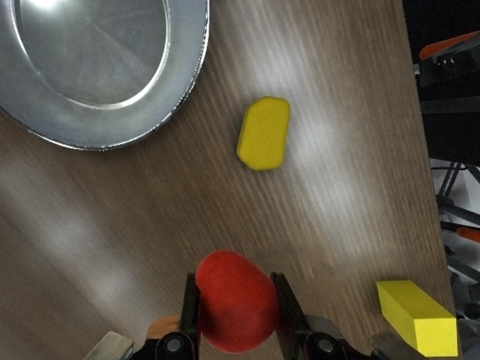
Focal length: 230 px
- Would the hand remain short of the yellow block at x=427, y=314 following a 1 centimeter forward move along its axis? (Y/N)
- Y
- Does the end effector need a leftward or rightward shift to align with the yellow block at x=427, y=314?
- Right
- Please report the up or down distance, in the wrist camera image, between the gripper's pointing line and the yellow block at x=427, y=314.
- Down by 4 centimeters
